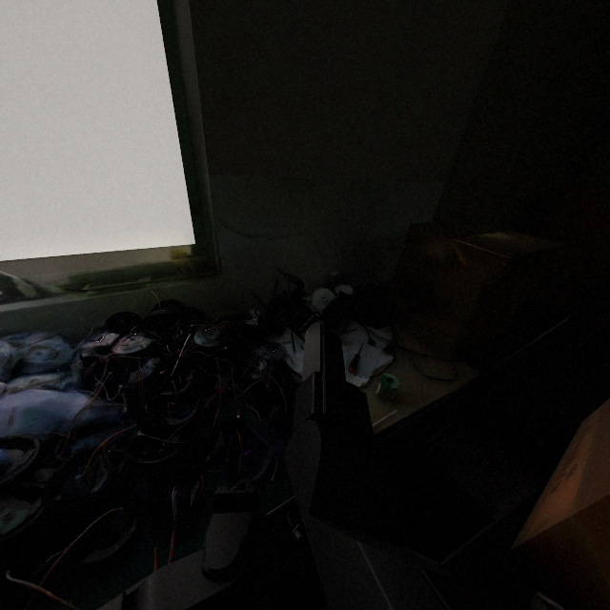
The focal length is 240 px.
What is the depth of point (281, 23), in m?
0.640
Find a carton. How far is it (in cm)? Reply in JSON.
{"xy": [454, 264], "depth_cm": 82.3}
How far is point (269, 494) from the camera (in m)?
0.507
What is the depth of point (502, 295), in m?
0.820
